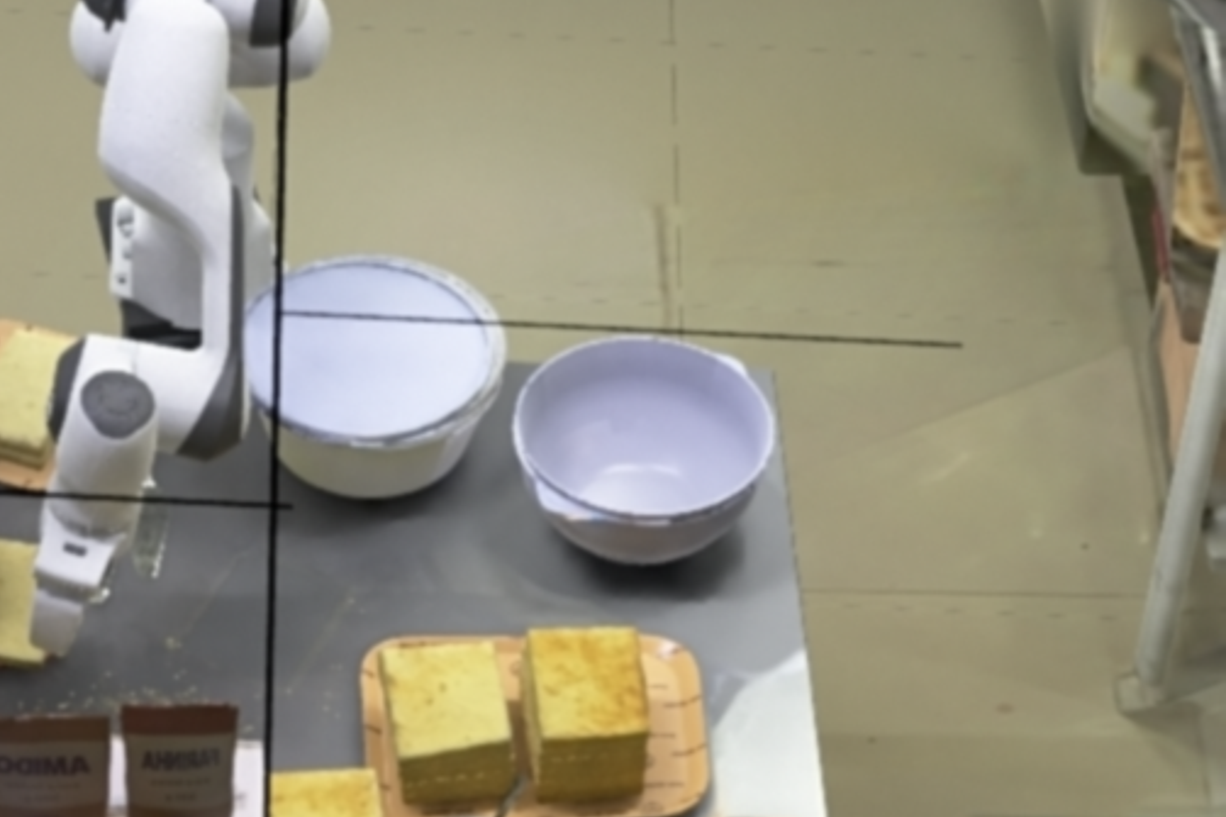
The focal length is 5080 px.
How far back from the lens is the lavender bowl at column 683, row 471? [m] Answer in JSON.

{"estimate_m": 5.13}

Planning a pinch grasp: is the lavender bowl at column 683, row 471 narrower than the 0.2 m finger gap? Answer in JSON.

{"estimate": false}

